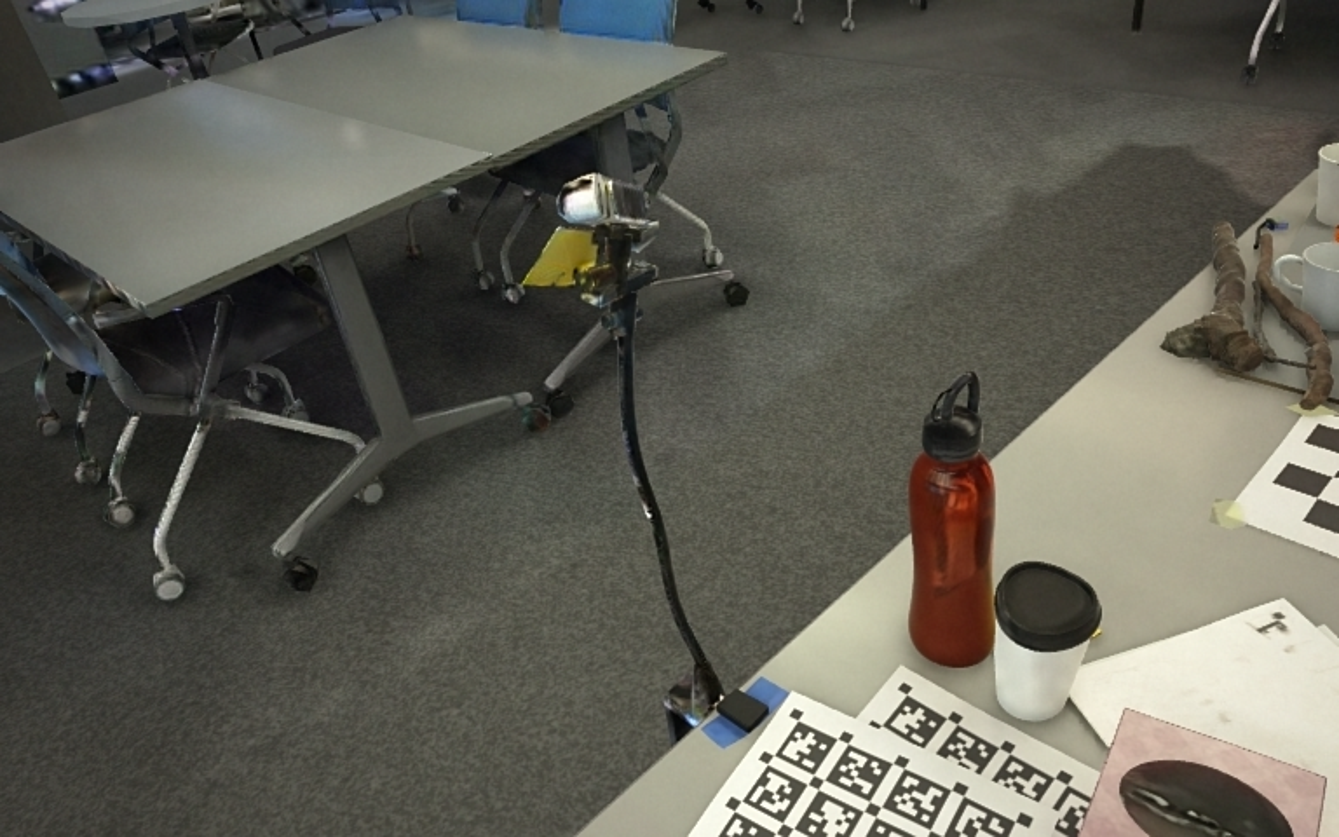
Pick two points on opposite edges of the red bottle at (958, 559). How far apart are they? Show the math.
True size ≈ 6.1 cm
Endpoints: (913, 559), (992, 559)
Size in the image = 992 - 913 = 79 px
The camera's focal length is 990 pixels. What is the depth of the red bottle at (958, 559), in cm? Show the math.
Distance from the camera = focal length × true size / size in the image = 990 × 6.1 / 79 = 76.4 cm
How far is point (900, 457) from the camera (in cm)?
225.9
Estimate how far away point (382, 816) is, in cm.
166.1
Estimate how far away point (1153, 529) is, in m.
0.938
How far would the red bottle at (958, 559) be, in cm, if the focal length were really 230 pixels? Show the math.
Distance from the camera = focal length × true size / size in the image = 230 × 6.1 / 79 = 17.8 cm
